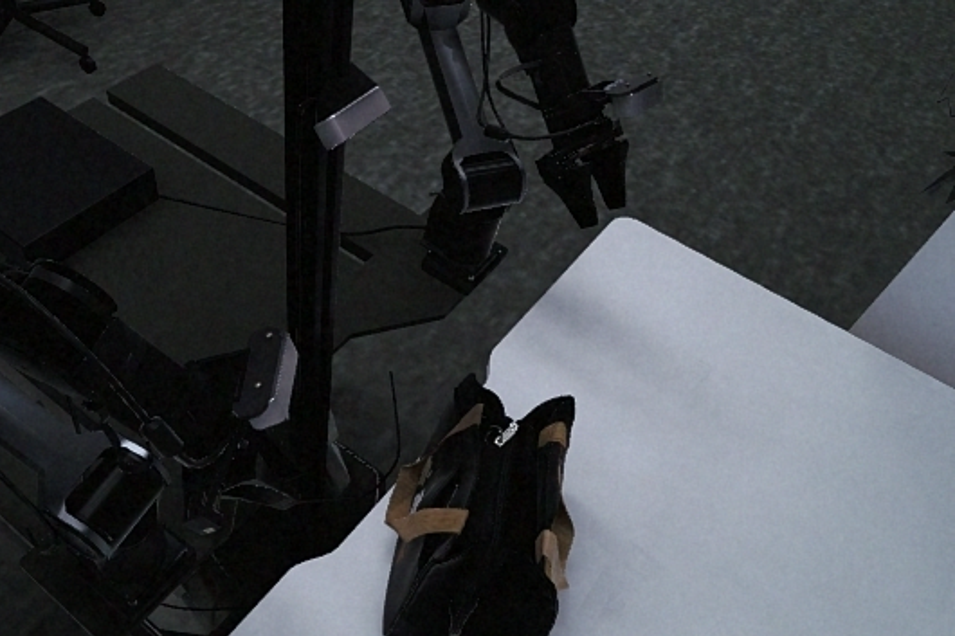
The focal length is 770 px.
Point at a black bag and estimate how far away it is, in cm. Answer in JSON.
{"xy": [487, 595], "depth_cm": 72.6}
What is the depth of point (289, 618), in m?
0.82
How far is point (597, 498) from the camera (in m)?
0.94
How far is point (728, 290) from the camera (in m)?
1.18
